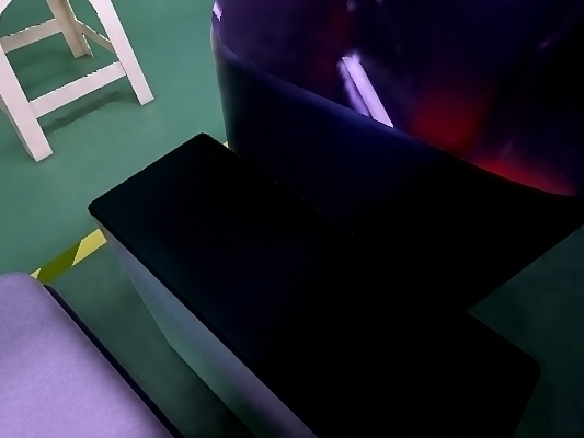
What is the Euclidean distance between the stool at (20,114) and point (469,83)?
Roughly 37 inches

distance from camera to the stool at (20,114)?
Roughly 34 inches

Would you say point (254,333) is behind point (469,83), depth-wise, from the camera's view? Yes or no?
No

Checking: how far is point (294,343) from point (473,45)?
Roughly 20 inches

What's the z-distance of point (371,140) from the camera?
Roughly 12 inches

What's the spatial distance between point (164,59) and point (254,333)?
Roughly 47 inches

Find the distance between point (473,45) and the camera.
Roughly 22 inches

